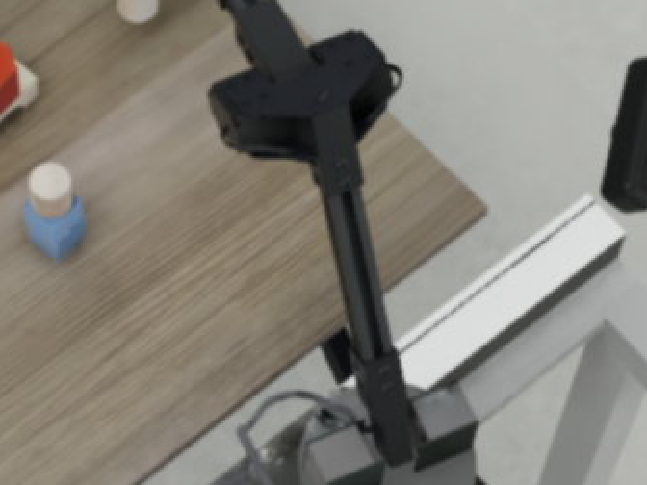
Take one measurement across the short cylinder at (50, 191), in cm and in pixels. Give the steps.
Actual span ~ 4.0 cm
Edge pixels: (50, 161), (50, 218)
Apparent span = 218 - 161 = 57 px
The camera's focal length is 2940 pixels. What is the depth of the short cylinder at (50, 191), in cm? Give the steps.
Depth = focal length * actual span / apparent span = 2940 * 4.0 / 57 = 206.3 cm
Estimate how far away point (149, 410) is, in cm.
200.2
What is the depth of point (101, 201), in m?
2.08
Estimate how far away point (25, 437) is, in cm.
199.3
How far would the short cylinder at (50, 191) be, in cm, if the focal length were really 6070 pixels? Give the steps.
Depth = focal length * actual span / apparent span = 6070 * 4.0 / 57 = 426.0 cm
